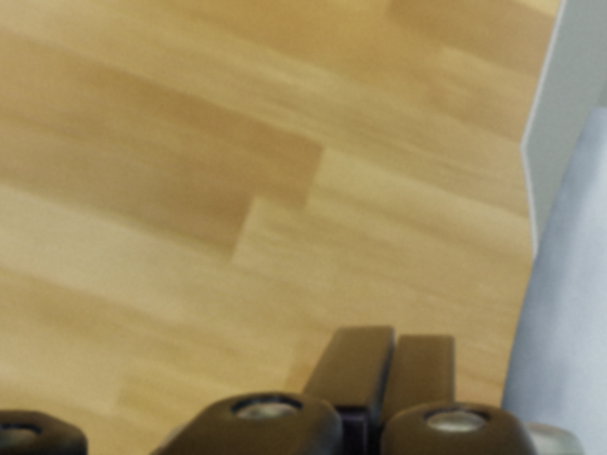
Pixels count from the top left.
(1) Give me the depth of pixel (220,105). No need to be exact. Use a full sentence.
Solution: The camera is separated from pixel (220,105) by 40 centimetres.
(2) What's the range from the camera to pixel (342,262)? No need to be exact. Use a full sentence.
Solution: Pixel (342,262) is at a depth of 41 centimetres.
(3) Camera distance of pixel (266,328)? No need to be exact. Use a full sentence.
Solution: The distance from the camera to pixel (266,328) is 40 centimetres.
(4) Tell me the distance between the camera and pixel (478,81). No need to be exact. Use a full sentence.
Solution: The picture puts pixel (478,81) at a depth of 41 centimetres.
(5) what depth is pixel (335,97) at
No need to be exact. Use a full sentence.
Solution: The distance from the camera to pixel (335,97) is 40 centimetres.
